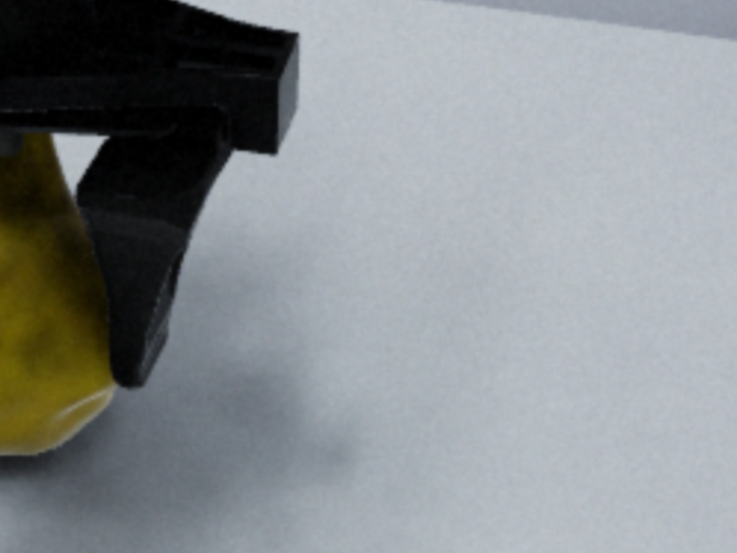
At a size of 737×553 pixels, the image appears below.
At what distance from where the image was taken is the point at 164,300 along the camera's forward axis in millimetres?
406

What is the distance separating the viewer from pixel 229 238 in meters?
0.543

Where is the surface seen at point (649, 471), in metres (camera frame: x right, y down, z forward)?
(0.072, 0.050, 0.447)

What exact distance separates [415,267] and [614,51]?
23.0 cm

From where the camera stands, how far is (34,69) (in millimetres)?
343

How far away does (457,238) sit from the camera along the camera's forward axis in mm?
558

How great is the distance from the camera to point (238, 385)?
465mm

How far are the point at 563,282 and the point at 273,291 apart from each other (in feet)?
0.299

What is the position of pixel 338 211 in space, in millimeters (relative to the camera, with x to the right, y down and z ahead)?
(-10, -21, 567)

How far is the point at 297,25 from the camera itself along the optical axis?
2.379ft

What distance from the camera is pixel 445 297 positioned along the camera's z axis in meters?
0.521

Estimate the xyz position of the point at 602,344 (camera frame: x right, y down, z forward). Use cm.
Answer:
(6.7, 2.0, 50.4)

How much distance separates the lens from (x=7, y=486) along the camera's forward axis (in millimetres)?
414

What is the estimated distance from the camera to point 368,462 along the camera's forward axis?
43.8 cm
